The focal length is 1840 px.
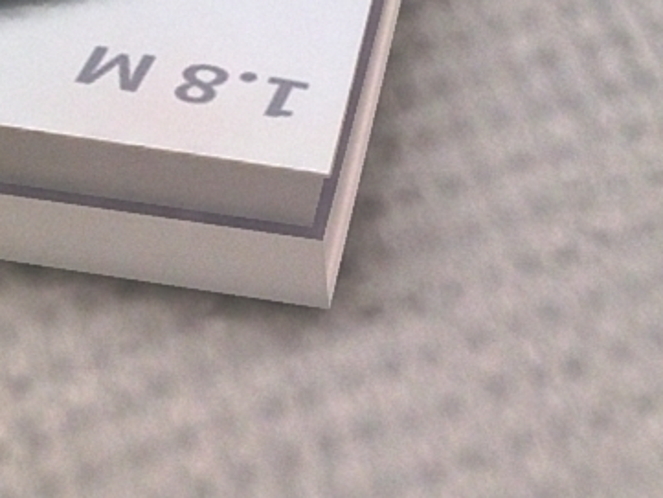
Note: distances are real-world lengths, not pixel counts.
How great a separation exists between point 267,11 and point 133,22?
2.4cm

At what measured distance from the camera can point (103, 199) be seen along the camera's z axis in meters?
0.33

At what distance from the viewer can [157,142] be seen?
314 mm

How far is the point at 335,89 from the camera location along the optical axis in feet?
1.05

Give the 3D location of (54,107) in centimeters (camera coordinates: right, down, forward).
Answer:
(-4.8, -2.4, 31.9)

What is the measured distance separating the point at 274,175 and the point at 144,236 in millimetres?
33

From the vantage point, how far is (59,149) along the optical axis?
0.32 meters

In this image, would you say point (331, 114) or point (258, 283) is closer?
point (331, 114)

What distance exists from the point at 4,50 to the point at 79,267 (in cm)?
4.5

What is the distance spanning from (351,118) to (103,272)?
2.16 inches

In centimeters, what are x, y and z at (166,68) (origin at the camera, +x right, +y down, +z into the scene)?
(-2.9, -3.2, 32.3)

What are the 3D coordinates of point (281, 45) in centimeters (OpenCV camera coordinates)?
(-0.9, -3.6, 32.6)

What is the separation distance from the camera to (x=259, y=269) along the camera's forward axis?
1.105ft

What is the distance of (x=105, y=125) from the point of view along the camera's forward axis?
316 mm

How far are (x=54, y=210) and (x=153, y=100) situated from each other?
3.1cm

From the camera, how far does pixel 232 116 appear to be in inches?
12.49

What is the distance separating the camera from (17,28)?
12.96 inches

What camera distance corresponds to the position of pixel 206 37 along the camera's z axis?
0.33 m
